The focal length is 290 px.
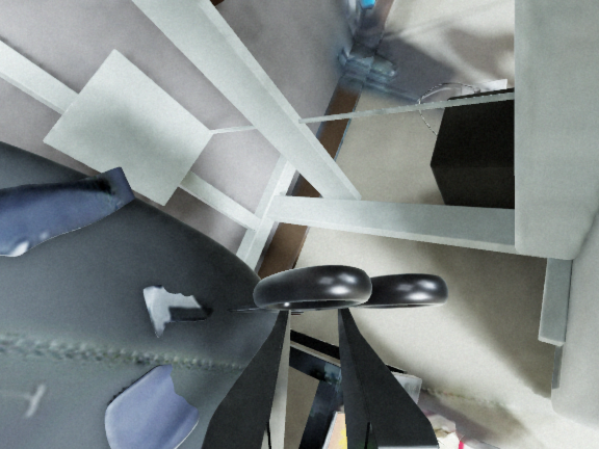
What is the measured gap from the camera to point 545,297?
0.44m

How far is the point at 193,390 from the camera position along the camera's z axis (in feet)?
0.83

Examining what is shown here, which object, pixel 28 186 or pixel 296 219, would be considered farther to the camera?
pixel 296 219

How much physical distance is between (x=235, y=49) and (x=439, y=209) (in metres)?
0.48

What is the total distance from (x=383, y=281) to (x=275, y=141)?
1.854 feet

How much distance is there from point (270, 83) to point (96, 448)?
47.9cm

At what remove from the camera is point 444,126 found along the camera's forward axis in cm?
53.0

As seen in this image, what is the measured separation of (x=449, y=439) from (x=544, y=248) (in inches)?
12.10

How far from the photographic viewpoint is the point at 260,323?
0.31m

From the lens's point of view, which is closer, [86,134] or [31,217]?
[31,217]

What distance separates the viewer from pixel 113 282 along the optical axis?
19.6cm

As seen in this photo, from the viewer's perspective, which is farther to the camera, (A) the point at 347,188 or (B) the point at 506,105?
(A) the point at 347,188

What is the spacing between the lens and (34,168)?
0.535 ft

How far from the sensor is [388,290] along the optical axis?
86mm

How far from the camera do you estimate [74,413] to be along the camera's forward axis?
18.9cm

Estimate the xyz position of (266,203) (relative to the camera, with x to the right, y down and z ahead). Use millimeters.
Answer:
(-102, -66, 911)

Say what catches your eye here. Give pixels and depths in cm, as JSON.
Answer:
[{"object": "scissors", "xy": [400, 292], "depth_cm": 8.4}, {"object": "blue fabric scrap", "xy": [24, 217], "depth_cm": 15.4}]

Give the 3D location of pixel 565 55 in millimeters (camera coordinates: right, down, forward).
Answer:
(161, -102, 171)
